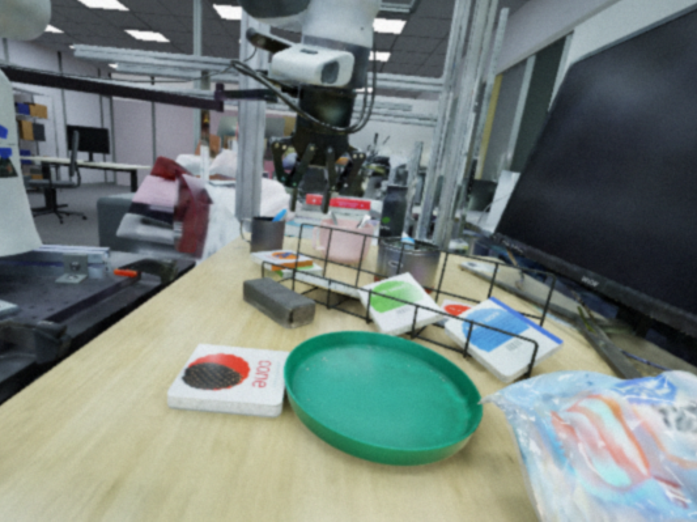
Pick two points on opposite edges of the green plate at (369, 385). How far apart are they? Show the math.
True size ≈ 18.0 cm
Edge pixels: (283, 365), (475, 429)
Apparent size = √((475 − 283)² + (429 − 365)²) = 202 px
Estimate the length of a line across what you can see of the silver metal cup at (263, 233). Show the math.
True size ≈ 10.8 cm
Edge pixels: (240, 236), (284, 231)
Apparent size = √((284 − 240)² + (236 − 231)²) = 44 px
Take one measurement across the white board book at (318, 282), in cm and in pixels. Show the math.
True size ≈ 10.3 cm
Edge pixels: (295, 275), (358, 294)
Apparent size = √((358 − 295)² + (294 − 275)²) = 66 px
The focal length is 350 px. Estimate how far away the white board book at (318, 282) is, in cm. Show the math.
Depth = focal length × true size / apparent size = 350 × 10.3 / 66 = 54.6 cm
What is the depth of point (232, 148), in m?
2.23
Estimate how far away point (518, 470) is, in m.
0.27
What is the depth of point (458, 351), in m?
0.44
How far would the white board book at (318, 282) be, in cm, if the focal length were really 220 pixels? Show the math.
Depth = focal length × true size / apparent size = 220 × 10.3 / 66 = 34.3 cm
